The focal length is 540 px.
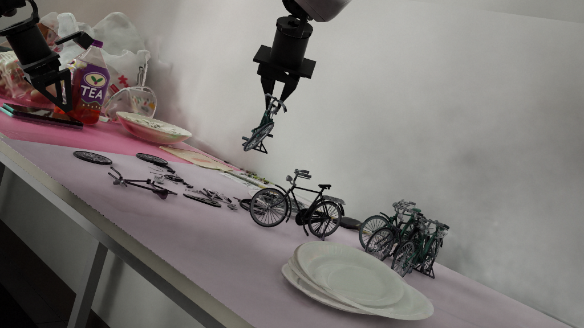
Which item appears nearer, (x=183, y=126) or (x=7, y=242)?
(x=183, y=126)

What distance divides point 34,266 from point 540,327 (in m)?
1.847

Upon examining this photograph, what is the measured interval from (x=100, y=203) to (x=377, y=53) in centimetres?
72.4

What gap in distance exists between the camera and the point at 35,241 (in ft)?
6.924

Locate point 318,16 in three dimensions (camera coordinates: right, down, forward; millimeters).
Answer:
(38, -213, 780)

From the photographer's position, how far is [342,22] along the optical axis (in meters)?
1.289

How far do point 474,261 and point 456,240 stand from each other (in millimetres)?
52

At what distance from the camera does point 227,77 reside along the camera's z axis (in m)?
1.522

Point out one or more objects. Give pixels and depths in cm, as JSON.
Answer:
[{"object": "green bicycle", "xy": [395, 217], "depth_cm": 97.7}, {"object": "black phone", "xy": [69, 119], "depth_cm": 123.3}, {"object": "white bowl", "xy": [140, 131], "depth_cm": 137.9}, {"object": "model wheel", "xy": [86, 158], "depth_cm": 95.7}]

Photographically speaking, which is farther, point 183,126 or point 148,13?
point 148,13

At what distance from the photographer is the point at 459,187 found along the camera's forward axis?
105.9cm

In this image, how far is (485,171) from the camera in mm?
1032

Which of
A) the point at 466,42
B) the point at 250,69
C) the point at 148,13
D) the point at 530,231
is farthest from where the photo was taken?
the point at 148,13

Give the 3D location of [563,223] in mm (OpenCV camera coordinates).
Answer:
(469, 103, 935)

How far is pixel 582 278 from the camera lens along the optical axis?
90.7 centimetres

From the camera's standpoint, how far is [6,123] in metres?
1.054

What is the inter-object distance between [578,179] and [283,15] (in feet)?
2.690

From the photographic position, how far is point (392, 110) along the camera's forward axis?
1.174m
